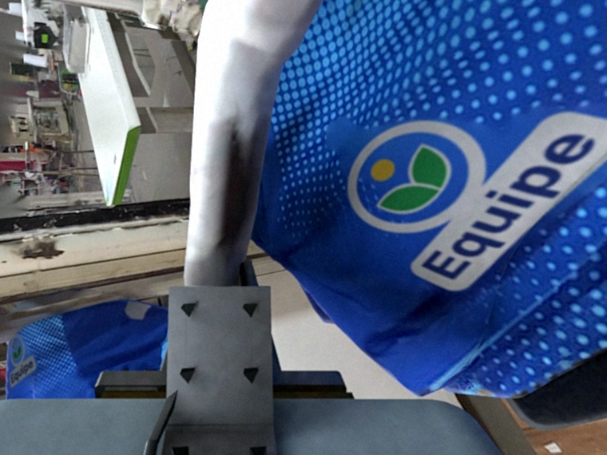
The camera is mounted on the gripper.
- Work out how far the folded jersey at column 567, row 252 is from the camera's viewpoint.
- Around 6.6 inches
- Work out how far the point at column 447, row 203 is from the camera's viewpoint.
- Around 6.7 inches
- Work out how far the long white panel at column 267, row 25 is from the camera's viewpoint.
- Around 4.2 inches
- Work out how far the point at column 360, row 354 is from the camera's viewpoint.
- Around 41.3 inches
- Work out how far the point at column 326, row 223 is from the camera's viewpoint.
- Around 8.4 inches
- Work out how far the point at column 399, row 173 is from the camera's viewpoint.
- Around 6.9 inches
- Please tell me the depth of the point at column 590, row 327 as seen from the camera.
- Around 6.9 inches
